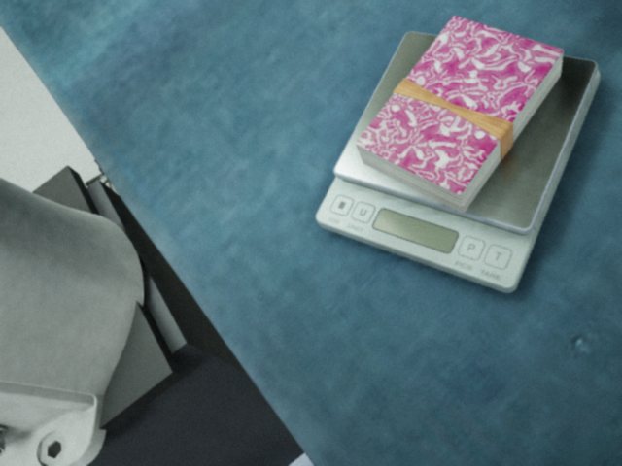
Of the point at (550,393) and the point at (449,33), which one is farther from the camera?
Answer: My answer is the point at (449,33).
Is the pink card pack at (426,116) or is the point at (202,163) the farther one from the camera?
Answer: That's the point at (202,163).
Please tell me the depth of the digital scale at (538,157) as seen from the camera.
Answer: Roughly 262 millimeters from the viewpoint.
Find which of the point at (328,28) and the point at (407,127) lies farther from the camera.
Answer: The farther one is the point at (328,28).
The point at (53,356) — depth?
Answer: Roughly 264 millimeters.
need distance the pink card pack at (426,116) to the point at (449,33)
Answer: The distance is about 50 millimeters.
i need the depth for the point at (373,145)
Answer: The point at (373,145) sits about 270 millimeters away.
